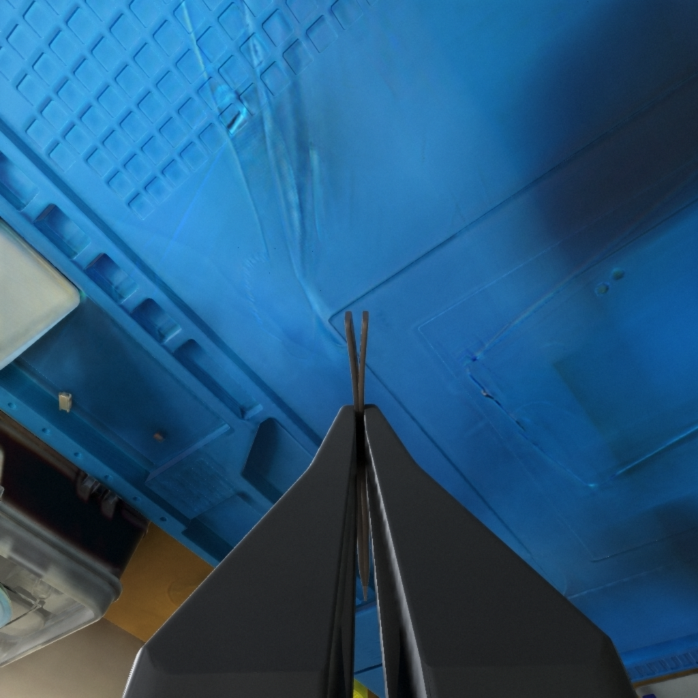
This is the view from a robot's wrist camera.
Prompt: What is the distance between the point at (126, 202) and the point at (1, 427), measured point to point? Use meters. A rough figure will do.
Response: 0.10m

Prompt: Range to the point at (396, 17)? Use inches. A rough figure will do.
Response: 4in

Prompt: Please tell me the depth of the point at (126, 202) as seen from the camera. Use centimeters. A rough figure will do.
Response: 14cm

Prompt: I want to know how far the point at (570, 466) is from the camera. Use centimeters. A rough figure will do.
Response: 18cm

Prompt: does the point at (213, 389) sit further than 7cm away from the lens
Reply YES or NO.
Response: YES

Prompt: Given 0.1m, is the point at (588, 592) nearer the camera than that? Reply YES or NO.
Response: NO

